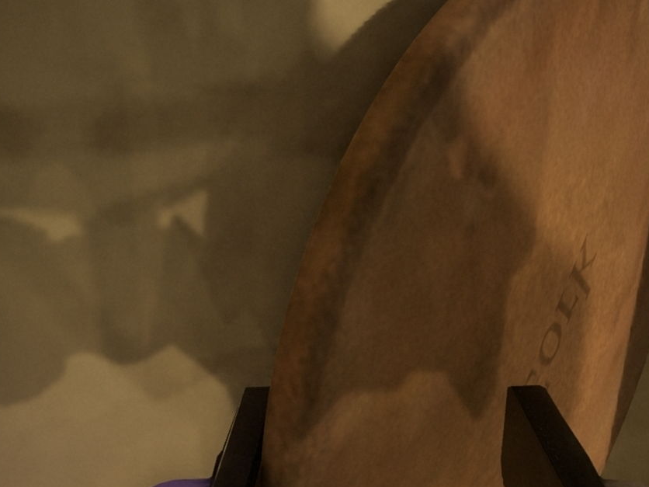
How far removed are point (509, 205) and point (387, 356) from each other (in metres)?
0.042

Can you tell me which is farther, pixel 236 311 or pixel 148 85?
pixel 236 311

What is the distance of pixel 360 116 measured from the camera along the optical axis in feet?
0.480

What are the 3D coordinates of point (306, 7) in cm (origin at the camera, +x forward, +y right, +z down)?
(13.2, -0.4, -4.7)

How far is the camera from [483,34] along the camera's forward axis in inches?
4.24

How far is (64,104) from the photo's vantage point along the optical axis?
0.368 feet

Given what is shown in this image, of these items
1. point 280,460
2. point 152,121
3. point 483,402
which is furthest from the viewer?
point 483,402

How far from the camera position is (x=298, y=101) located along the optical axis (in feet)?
0.448

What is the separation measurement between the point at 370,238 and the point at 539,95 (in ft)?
0.174

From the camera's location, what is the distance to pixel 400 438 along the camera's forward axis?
0.120 metres

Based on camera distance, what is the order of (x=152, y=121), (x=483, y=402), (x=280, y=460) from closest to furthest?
(x=280, y=460)
(x=152, y=121)
(x=483, y=402)

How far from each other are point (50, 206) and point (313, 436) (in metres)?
0.060

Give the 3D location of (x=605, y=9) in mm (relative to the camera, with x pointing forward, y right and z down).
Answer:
(140, 61, -50)

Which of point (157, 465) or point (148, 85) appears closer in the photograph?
point (148, 85)

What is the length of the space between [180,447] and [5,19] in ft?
0.302

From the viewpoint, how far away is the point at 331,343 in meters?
0.098

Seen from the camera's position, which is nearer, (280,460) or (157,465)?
(280,460)

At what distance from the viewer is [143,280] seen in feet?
0.423

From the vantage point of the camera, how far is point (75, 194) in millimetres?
117

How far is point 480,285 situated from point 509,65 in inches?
1.64

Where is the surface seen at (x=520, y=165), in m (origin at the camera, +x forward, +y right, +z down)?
(0.128, 0.039, -0.015)

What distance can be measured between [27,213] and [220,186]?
0.036 m

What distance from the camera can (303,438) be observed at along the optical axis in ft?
0.324
